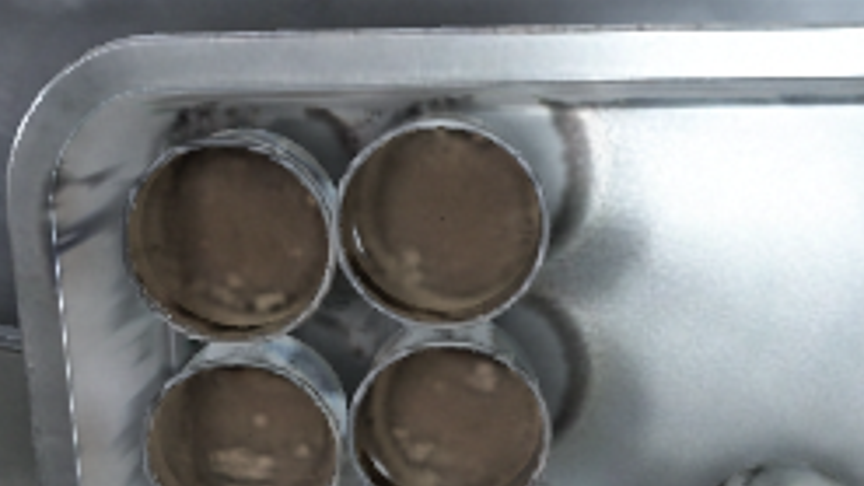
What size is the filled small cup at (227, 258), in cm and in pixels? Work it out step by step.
Physical size ≈ 4.4 cm
Opposite edges: (227, 130), (227, 346)
Size in the image = 346 - 130 = 216 px
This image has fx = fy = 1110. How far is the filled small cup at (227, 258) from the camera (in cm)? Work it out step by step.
Distance from the camera = focal length * physical size / size in the image = 1110 * 4.4 / 216 = 22.6 cm
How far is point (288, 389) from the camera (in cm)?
23.7
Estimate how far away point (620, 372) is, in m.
0.252
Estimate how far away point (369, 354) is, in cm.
25.1
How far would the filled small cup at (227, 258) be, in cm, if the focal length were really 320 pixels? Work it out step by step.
Distance from the camera = focal length * physical size / size in the image = 320 * 4.4 / 216 = 6.5 cm
